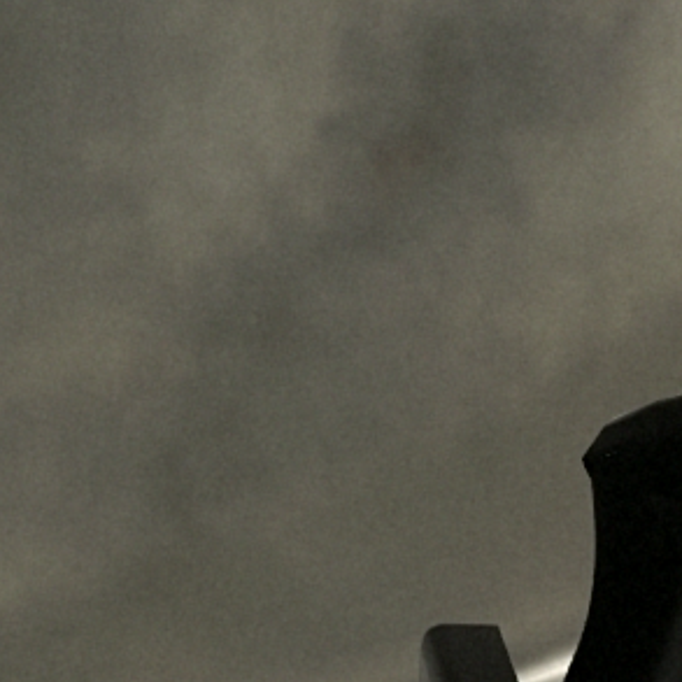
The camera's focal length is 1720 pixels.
The distance between the camera and the surface at column 545, row 268 comes out to 33.0 centimetres.
The camera sees the surface at column 408, row 296 at a depth of 33.5 centimetres.
Looking through the camera, the surface at column 652, row 524 is about 11.6 centimetres away.
